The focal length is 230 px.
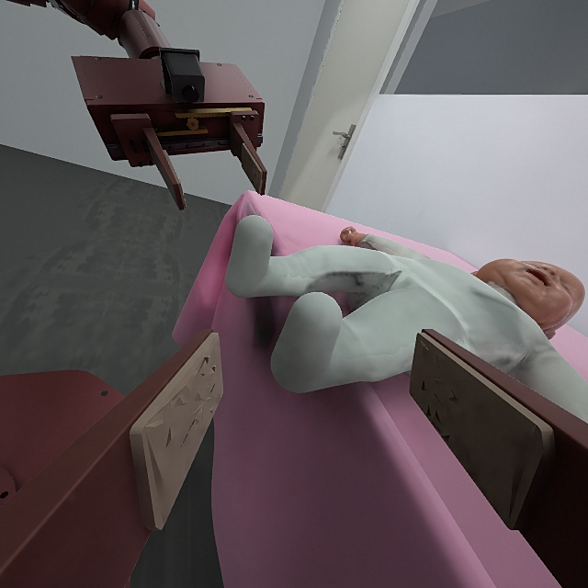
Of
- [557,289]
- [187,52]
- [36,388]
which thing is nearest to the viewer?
[187,52]

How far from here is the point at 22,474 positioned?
15.71 inches

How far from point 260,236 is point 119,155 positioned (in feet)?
0.50

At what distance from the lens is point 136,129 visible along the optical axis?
18.2cm

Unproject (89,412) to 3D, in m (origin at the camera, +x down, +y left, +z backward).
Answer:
(0.253, 0.435, -0.499)

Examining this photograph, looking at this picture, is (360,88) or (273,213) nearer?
(273,213)

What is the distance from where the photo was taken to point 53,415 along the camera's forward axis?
0.47 meters

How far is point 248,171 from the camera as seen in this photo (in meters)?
0.21

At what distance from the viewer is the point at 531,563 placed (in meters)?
0.12

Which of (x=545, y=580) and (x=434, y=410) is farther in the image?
(x=545, y=580)

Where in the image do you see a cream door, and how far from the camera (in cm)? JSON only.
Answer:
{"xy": [318, 176], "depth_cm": 179.3}

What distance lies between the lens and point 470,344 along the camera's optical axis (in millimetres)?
184

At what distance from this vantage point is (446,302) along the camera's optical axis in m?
0.20

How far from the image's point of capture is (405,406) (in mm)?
177

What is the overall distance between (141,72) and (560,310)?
19.02 inches

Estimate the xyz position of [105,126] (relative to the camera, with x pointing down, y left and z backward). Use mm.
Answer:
(-131, 147, -183)

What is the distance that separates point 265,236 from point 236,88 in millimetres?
171

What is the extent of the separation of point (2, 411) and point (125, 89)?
0.64 metres
